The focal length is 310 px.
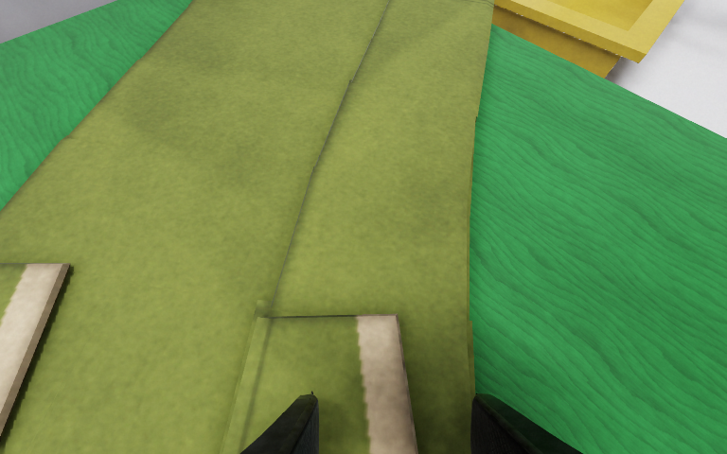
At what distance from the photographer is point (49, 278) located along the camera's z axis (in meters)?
0.13

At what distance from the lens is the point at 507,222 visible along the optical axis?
159mm

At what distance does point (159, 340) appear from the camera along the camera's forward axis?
12.5cm

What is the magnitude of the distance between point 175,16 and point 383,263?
26.2 centimetres

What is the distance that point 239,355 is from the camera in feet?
0.40

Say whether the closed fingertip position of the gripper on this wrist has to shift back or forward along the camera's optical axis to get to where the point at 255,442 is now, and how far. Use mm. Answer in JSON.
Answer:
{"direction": "back", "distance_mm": 26}

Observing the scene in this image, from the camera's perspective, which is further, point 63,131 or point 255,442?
point 63,131

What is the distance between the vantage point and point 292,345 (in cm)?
11.7

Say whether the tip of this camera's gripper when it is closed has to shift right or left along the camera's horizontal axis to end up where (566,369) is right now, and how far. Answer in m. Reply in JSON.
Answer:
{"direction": "right", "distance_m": 0.073}

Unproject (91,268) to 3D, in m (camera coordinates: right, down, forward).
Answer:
(-0.122, 0.018, 0.139)

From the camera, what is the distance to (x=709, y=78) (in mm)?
335

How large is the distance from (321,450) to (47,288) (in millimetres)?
130

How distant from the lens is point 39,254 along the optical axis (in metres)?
0.14

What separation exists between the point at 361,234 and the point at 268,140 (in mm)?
82

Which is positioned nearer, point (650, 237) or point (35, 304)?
point (35, 304)

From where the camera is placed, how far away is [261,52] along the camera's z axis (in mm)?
216

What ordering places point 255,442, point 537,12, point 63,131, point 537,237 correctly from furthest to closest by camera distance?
point 537,12 > point 63,131 > point 537,237 > point 255,442

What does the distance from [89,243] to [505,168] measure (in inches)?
8.41

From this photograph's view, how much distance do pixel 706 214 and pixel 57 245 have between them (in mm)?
322

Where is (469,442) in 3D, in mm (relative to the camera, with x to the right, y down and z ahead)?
(37, 75, 108)

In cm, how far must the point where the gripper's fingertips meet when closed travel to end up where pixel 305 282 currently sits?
6.4

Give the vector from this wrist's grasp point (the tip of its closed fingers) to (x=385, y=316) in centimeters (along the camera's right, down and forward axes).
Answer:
(0.0, -2.4, 3.0)

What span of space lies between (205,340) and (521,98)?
0.738ft

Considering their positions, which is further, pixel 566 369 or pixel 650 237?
pixel 650 237

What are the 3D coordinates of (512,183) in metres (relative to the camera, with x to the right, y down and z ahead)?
(0.082, -0.024, 0.171)

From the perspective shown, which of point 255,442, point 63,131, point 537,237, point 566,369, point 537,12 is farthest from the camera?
point 537,12

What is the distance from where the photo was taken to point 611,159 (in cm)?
18.0
